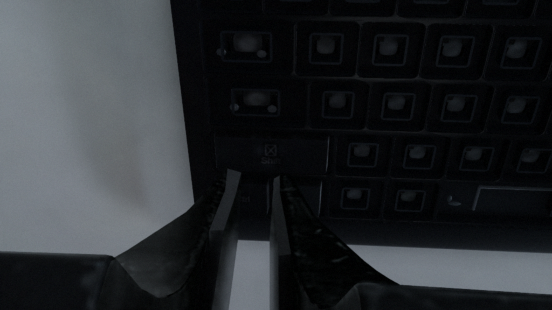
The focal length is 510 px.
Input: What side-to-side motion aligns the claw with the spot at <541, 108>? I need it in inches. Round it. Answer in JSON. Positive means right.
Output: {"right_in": 4}
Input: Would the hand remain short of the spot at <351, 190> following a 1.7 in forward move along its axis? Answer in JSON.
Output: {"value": false}
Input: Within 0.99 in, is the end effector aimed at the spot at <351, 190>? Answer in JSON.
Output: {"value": false}
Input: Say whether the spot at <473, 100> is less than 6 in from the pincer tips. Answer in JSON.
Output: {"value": true}
